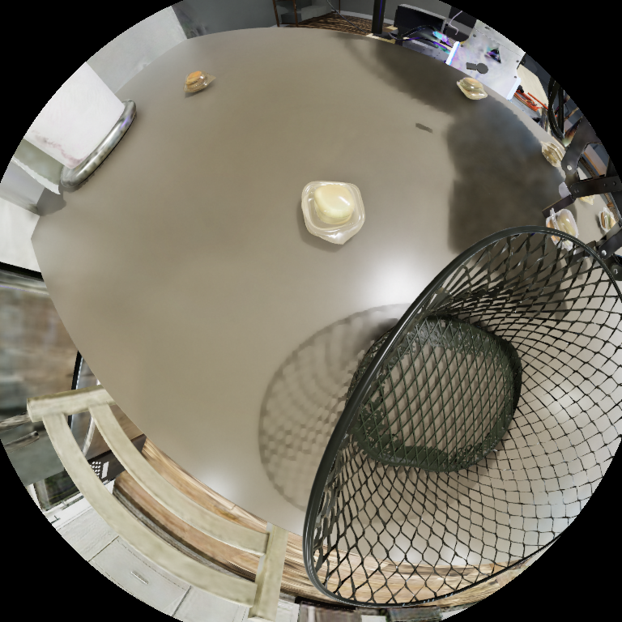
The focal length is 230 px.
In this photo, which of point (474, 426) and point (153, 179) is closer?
point (474, 426)

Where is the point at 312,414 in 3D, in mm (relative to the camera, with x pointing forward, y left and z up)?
(145, -1, -69)

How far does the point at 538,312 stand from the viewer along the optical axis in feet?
0.29

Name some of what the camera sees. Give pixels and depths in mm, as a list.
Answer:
- black mesh bin [509,355]: 135 mm
- wooden chair [232,533]: 223 mm
- silver paper towel holder [116,134]: 173 mm

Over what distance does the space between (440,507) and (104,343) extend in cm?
34.8

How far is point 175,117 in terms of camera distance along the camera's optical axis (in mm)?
184

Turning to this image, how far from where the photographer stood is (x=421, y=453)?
0.13m

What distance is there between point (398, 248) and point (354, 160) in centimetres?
8.3

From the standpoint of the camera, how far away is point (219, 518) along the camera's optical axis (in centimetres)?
24.1

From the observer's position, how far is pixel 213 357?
0.15m

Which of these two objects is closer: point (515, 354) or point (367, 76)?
point (515, 354)

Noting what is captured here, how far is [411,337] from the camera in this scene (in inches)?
5.61

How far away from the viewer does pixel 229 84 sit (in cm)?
18.3

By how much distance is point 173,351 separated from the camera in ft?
0.51

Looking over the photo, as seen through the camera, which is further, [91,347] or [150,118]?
[150,118]

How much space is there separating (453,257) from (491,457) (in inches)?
6.96

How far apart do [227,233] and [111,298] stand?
0.453 ft

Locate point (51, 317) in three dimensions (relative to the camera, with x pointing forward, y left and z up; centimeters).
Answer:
(29.7, 61.3, -1.4)
